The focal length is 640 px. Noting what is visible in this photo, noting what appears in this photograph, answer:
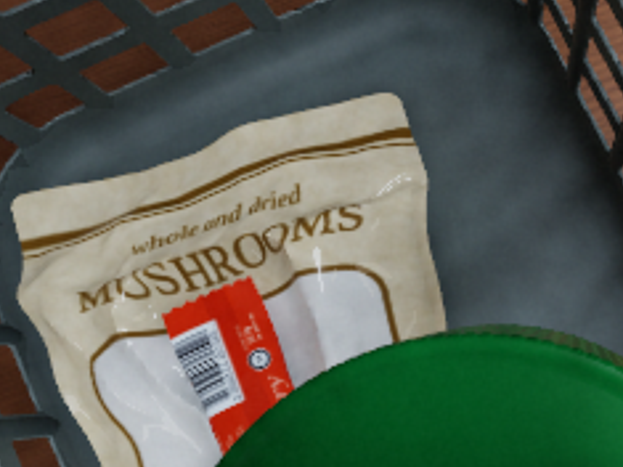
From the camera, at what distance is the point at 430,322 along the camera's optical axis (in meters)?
0.24

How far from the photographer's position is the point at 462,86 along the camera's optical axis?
10.78 inches

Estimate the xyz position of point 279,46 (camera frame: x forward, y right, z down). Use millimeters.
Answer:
(297, -5, -72)

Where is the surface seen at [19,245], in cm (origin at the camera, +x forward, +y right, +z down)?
(31.5, -10.0, 0.9)

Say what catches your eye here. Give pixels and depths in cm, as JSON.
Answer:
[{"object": "grey plastic basket", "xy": [497, 163], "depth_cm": 26.1}]

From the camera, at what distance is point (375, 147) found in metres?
0.26

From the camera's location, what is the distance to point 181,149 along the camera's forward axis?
0.31 m

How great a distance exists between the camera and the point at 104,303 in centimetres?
26.7

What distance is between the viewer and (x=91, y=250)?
28.5cm

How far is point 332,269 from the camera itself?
240 mm

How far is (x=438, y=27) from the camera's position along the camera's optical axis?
0.28 meters
